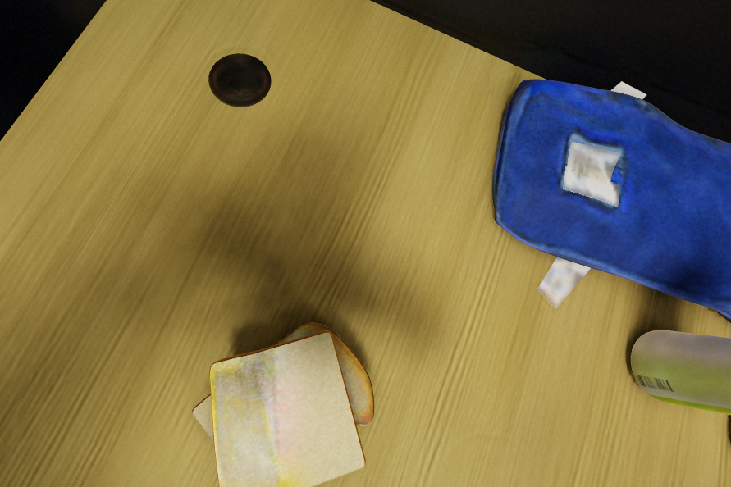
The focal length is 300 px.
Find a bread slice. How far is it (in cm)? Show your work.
Pixel: (258, 447)
Edges: (213, 440), (350, 404)
Span in pixels = sqrt((350 - 213)**2 + (440 - 404)**2) = 142 px
Real span ~ 9.2 cm
Distance = focal length * real span / span in pixels = 300 * 9.2 / 142 = 19.4 cm
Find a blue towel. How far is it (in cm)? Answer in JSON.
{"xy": [625, 168], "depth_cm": 27.6}
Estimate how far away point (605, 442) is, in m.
0.264
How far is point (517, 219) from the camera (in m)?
0.278
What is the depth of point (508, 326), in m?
0.273
